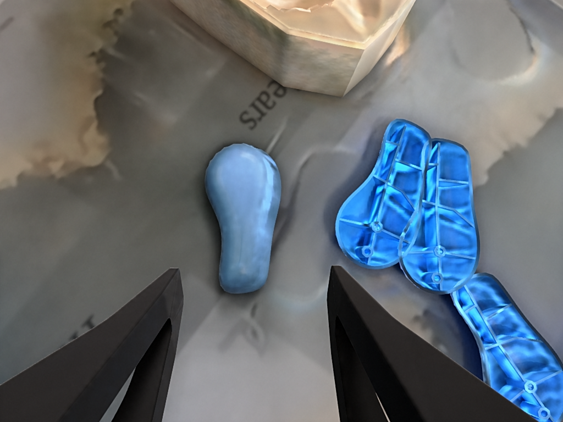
in the picture how much farther away the spot at pixel (x=244, y=195) is than the spot at pixel (x=156, y=299)
Answer in m. Number only. 0.084
From this vantage point, how far off is the spot at pixel (x=267, y=179) in m? Number only. 0.178
How far from the camera would you say the spot at pixel (x=371, y=187) is in m? Number only. 0.185
What's the 3D distance the spot at pixel (x=366, y=180) to the spot at pixel (x=156, y=299) in m? Number only. 0.117
